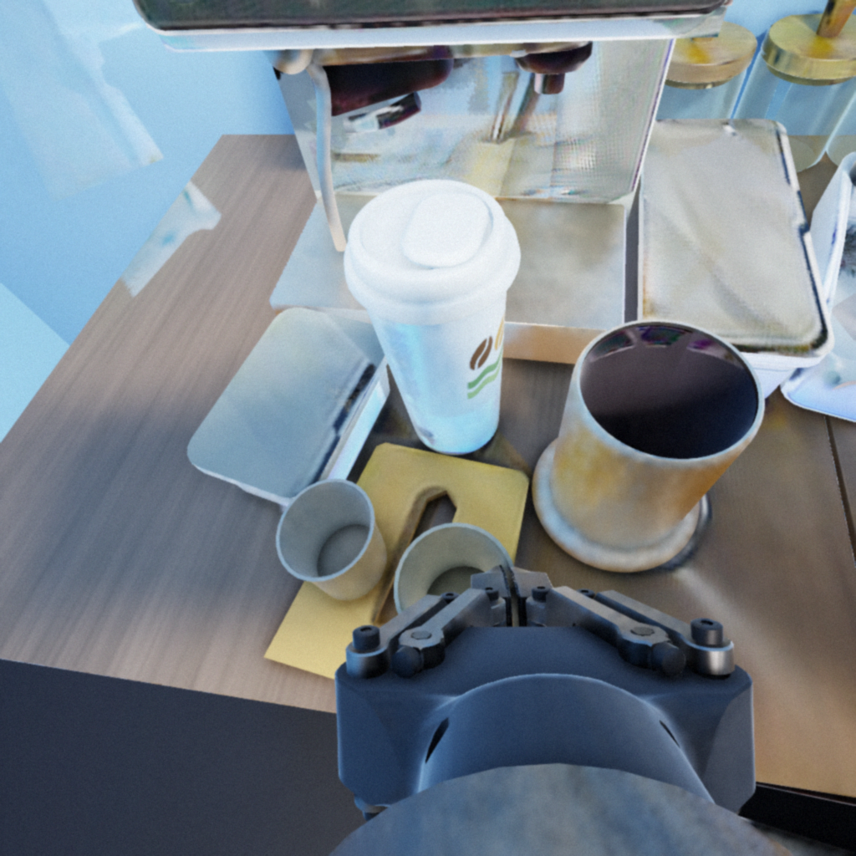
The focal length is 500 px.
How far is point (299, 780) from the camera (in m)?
0.921
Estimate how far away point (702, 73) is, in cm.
44.0
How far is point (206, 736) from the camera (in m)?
0.975
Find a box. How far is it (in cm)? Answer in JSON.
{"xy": [346, 459], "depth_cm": 36.7}
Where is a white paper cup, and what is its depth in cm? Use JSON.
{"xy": [429, 312], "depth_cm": 23.4}
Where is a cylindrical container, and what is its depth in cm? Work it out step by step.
Pixel: (659, 397)
Endpoints: (568, 553), (708, 330)
Size in pixels = √((708 - 568)² + (553 - 330)²) = 263 px
Physical size ≈ 15.8 cm
Distance from the camera = focal length × physical size / size in pixels = 500 × 15.8 / 263 = 30.0 cm
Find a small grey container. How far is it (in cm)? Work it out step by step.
Pixel: (324, 514)
Endpoints: (310, 485), (348, 600)
Size in pixels = √((348 - 310)² + (600 - 485)²) = 121 px
Physical size ≈ 7.7 cm
Distance from the camera = focal length × physical size / size in pixels = 500 × 7.7 / 121 = 31.8 cm
